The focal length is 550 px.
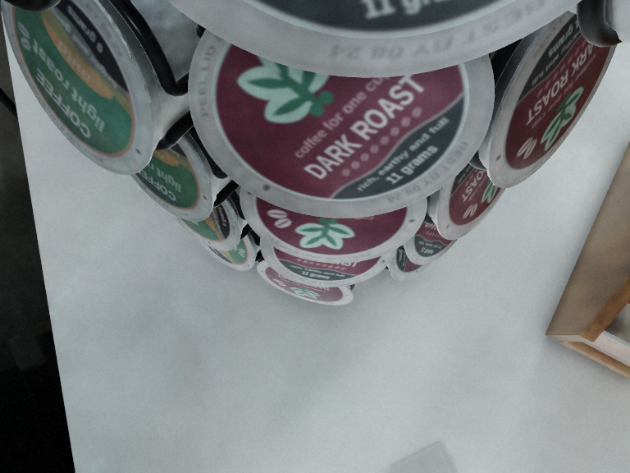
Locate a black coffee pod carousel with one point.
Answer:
(149, 46)

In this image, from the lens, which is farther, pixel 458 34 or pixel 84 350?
pixel 84 350

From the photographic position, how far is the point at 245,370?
0.34 meters

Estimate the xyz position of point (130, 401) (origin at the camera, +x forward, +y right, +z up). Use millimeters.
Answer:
(333, -112, -100)

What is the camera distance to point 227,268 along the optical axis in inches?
13.75

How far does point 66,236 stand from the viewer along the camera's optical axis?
0.35 m

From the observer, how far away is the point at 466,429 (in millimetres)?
328

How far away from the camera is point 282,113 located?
9.1 cm

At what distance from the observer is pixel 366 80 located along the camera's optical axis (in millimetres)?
85

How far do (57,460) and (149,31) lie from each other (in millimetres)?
1248

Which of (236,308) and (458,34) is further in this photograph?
(236,308)

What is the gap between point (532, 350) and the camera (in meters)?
0.34

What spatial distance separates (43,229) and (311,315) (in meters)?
0.18

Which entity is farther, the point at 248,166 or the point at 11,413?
the point at 11,413

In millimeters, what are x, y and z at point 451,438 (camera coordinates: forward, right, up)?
(327, 81, -121)

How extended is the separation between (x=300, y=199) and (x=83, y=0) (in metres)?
0.06

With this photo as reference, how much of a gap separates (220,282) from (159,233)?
5.1cm

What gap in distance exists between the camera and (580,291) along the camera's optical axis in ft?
1.04
